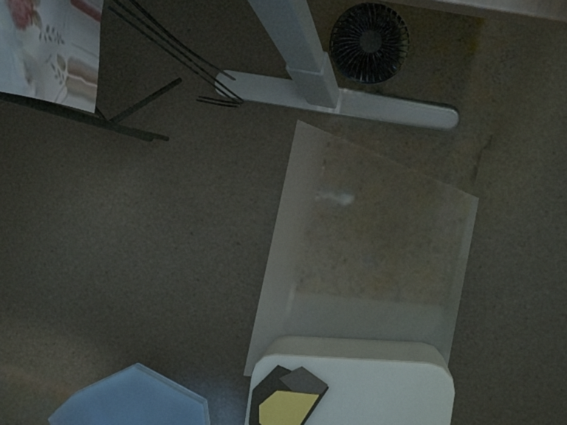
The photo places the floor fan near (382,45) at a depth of 1.3m.
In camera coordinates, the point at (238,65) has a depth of 1.4m.
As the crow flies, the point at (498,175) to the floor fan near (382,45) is 0.5m.
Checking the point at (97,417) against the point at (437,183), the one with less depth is the point at (97,417).
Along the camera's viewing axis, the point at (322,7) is 1.4m out.
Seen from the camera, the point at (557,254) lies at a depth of 1.3m.
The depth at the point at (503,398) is 1.3m.
